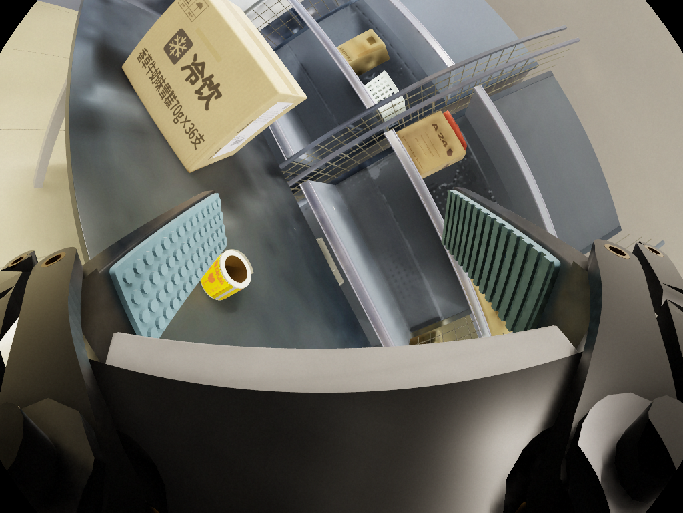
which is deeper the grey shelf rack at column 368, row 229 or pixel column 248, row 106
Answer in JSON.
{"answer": "grey shelf rack at column 368, row 229"}

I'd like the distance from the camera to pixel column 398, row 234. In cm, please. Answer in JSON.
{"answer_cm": 103.7}

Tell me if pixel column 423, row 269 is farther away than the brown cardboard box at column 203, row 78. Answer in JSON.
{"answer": true}

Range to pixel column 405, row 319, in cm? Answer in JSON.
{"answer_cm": 109.0}

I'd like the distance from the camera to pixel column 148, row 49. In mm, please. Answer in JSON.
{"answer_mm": 299}

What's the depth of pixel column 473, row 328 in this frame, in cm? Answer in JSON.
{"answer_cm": 112.6}

